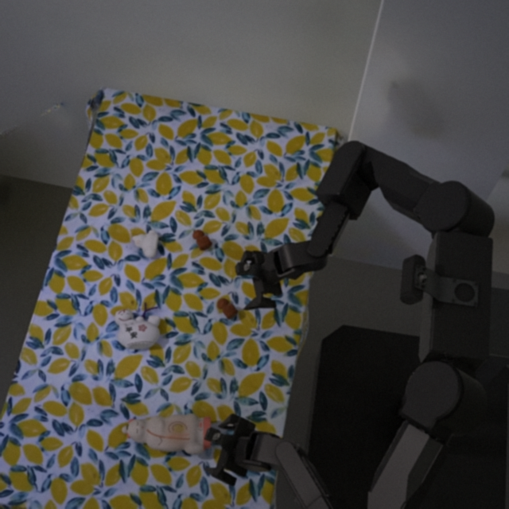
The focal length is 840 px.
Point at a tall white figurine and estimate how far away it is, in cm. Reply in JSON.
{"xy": [192, 439], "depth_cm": 204.1}
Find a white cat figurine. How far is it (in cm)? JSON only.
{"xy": [145, 336], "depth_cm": 215.0}
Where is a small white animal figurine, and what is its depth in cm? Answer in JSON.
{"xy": [147, 244], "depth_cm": 228.3}
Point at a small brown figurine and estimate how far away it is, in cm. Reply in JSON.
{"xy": [227, 310], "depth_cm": 220.9}
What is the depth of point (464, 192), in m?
1.724
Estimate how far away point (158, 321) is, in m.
2.195
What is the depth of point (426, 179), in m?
1.863
